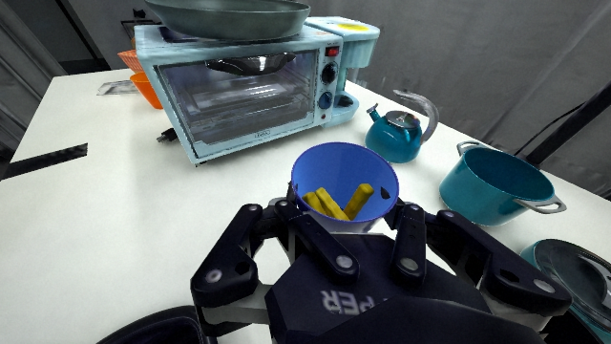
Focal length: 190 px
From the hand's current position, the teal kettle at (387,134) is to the right.
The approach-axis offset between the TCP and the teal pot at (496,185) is 16 centimetres.
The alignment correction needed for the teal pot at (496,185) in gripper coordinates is 32 centimetres right and 7 centimetres down.
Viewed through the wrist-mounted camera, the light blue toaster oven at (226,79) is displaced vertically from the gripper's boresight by 11 centimetres up.
